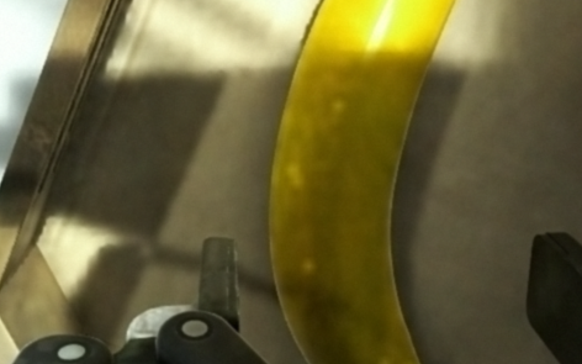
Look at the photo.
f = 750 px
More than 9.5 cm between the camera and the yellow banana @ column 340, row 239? Yes.
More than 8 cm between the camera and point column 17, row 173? Yes.
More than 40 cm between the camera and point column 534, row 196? No.
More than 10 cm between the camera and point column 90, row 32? Yes.
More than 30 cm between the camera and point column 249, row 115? No.
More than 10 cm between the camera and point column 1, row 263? Yes.
